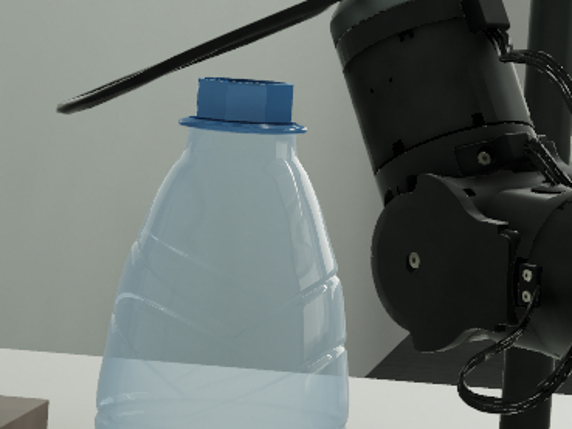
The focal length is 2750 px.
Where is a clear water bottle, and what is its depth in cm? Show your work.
Location: (202, 364)
Endpoints: (124, 266), (337, 266)
Size in the image = 337 - 124 = 213 px
Physical size ≈ 5.4 cm
Depth = focal length × physical size / size in the image = 2750 × 5.4 / 213 = 69.7 cm
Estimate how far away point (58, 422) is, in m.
1.342
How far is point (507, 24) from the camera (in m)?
0.935
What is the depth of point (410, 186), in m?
0.916
